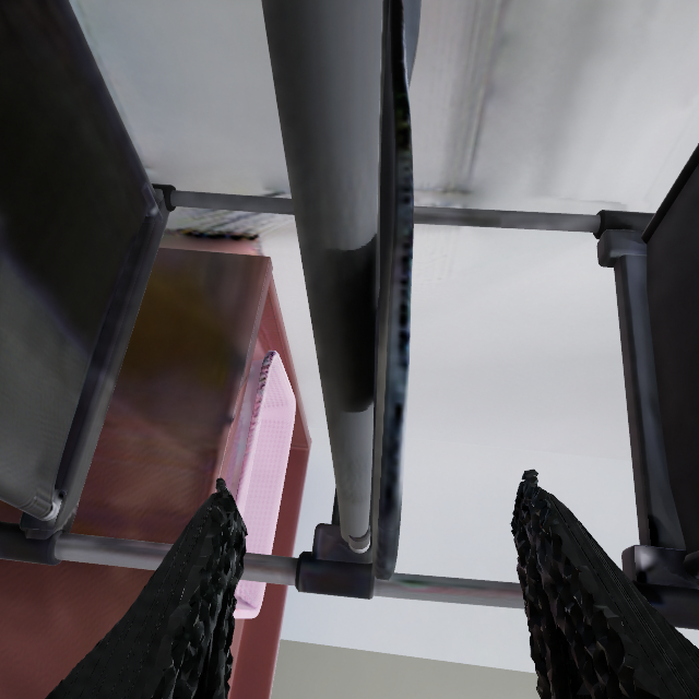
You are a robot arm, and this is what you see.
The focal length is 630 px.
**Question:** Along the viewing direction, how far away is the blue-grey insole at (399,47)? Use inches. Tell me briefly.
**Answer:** The depth is 5.6 inches.

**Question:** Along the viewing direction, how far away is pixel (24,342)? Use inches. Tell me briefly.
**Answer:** The depth is 12.5 inches.

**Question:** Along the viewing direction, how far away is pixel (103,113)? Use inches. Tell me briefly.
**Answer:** The depth is 14.5 inches.

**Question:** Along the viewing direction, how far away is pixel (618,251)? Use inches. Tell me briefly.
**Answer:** The depth is 17.1 inches.

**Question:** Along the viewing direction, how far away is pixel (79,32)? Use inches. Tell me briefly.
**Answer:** The depth is 13.1 inches.

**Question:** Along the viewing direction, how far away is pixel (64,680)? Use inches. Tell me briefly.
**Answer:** The depth is 2.9 inches.

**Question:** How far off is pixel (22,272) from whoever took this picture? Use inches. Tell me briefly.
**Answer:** It's roughly 12.3 inches from the lens.

